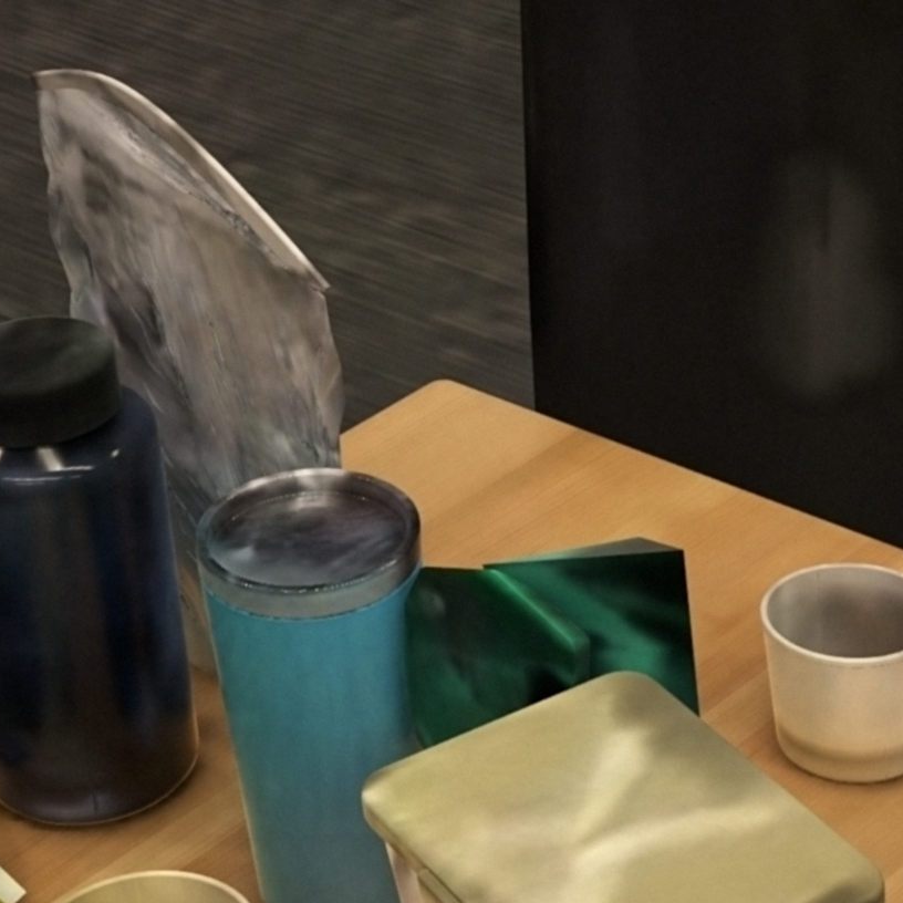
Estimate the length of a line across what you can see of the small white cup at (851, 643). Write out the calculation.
Actual size: about 9.6 cm
Edge pixels: (851, 563), (851, 782)
Size in pixels = 782 - 563 = 219 px
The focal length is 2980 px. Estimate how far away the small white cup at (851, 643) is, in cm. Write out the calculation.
Depth = focal length * actual size / size in pixels = 2980 * 9.6 / 219 = 130.6 cm
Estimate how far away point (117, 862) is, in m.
1.245
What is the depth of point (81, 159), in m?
1.282
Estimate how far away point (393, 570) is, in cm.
111.0
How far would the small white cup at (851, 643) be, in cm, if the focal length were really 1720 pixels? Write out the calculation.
Depth = focal length * actual size / size in pixels = 1720 * 9.6 / 219 = 75.4 cm
